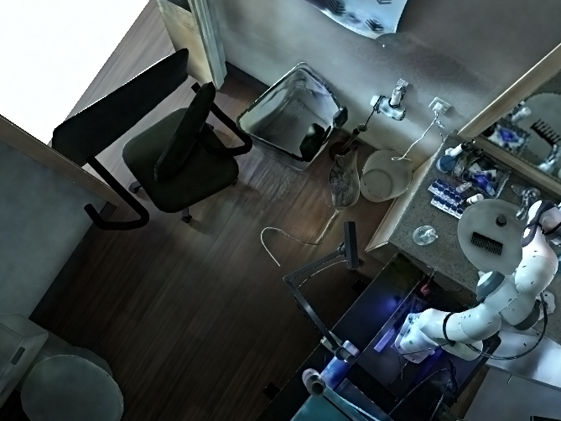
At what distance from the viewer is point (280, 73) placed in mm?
2947

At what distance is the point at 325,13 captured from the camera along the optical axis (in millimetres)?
2089

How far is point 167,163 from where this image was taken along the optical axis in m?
2.680

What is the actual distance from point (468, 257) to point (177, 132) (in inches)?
58.51

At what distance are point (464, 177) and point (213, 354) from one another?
1.718 m

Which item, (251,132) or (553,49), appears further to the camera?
(251,132)

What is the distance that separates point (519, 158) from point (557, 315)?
69.7cm

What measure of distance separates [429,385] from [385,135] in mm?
1275

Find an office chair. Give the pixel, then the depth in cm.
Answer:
(163, 154), 268.8 cm

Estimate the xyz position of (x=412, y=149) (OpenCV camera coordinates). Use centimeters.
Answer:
(69.6, -31.9, 287.3)

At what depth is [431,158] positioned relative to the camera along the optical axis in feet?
9.141

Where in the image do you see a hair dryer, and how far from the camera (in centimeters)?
[394, 110], 243.3 centimeters

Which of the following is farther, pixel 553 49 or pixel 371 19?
pixel 371 19

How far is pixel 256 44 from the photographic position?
2.772 meters

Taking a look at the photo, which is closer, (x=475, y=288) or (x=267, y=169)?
(x=475, y=288)

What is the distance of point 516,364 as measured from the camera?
8.720 feet

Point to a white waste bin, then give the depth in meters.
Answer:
(392, 178), 3.316 meters

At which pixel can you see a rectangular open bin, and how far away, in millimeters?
[270, 120], 3010 millimeters

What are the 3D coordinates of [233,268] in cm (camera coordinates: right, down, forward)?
(-27.6, 34.2, 324.1)

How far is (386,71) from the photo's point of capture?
2268 millimetres

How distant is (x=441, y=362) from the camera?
2405 millimetres
